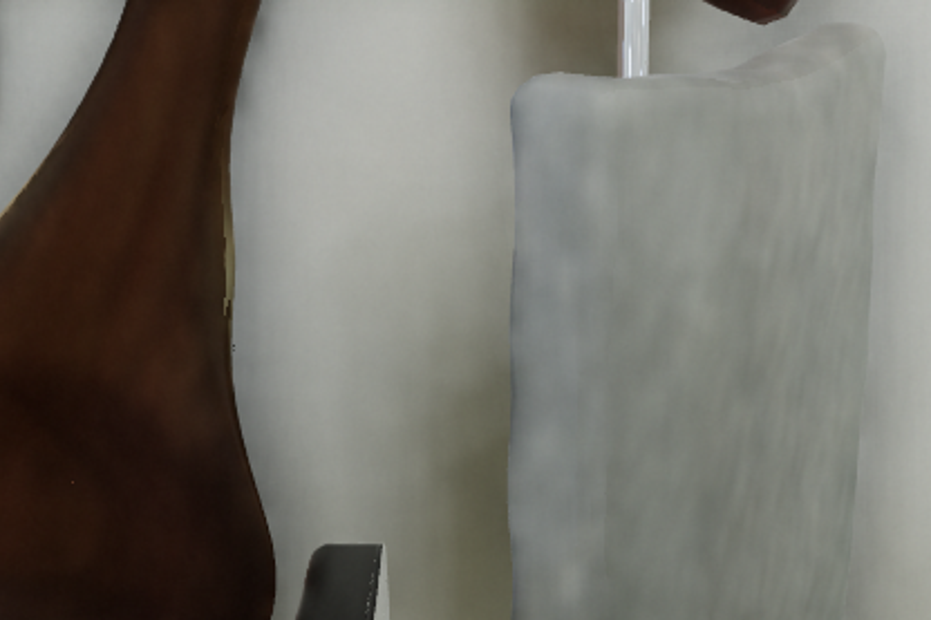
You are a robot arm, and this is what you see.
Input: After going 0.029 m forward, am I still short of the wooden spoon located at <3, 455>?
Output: yes
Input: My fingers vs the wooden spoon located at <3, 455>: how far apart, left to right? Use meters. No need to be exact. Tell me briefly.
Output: Estimate: 0.10 m left.
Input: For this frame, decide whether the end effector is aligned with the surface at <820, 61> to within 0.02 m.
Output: no
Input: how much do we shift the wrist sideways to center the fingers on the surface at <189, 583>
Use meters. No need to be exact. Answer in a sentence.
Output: I'd say 0.07 m left.
